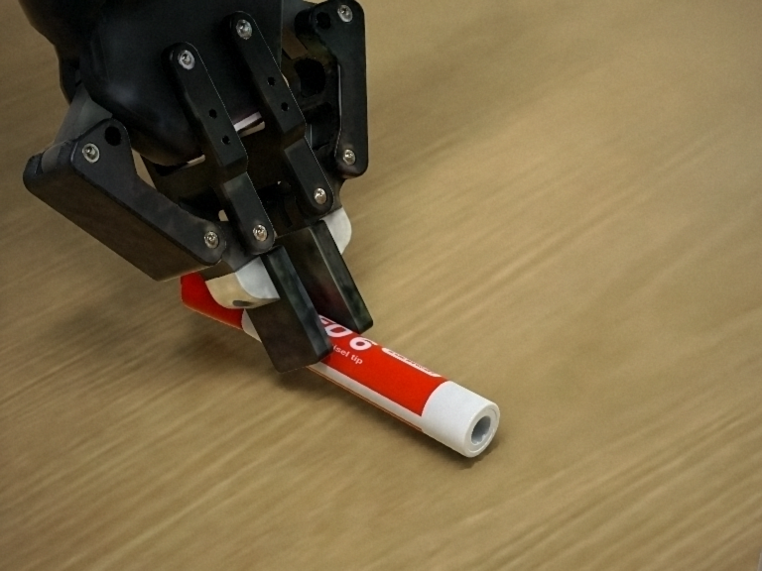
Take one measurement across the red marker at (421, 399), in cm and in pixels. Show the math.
Physical size ≈ 5.7 cm
Endpoints: (331, 352), (493, 436)
Size in the image = √((493 - 331)² + (436 - 352)²) = 182 px
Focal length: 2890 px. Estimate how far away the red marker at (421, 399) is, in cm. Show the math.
Distance from the camera = focal length · physical size / size in the image = 2890 · 5.7 / 182 = 90.5 cm
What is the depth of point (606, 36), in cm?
109.6
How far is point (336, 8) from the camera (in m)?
0.92
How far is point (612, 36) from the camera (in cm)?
109.6
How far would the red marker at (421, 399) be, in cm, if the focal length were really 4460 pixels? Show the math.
Distance from the camera = focal length · physical size / size in the image = 4460 · 5.7 / 182 = 139.7 cm
